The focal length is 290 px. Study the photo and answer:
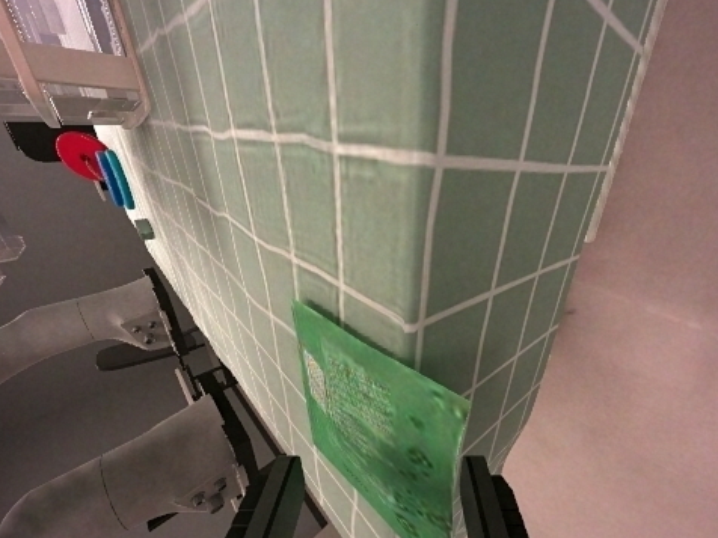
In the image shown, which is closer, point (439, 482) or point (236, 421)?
point (439, 482)

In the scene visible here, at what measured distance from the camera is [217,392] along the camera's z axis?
53.2 cm

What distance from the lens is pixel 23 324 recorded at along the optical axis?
2.364 ft

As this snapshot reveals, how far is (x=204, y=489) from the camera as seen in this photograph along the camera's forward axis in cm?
46.5

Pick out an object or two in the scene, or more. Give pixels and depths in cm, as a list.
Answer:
- green packet (401,467): 10.1 cm

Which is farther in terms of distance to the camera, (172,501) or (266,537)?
(172,501)

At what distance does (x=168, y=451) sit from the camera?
1.484 feet

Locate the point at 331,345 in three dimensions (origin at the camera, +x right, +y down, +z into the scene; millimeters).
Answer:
(-8, 32, 119)

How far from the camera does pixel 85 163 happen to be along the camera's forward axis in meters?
0.728

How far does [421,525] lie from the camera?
10.5 centimetres

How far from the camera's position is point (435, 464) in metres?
0.089

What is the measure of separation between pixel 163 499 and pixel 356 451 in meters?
0.476

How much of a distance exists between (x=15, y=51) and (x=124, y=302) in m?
0.704

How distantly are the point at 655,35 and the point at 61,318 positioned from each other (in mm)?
1293

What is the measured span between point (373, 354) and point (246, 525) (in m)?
0.060

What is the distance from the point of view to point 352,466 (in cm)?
13.5

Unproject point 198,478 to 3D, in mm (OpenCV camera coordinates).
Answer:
(-219, 305, 447)

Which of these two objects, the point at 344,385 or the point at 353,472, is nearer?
the point at 344,385
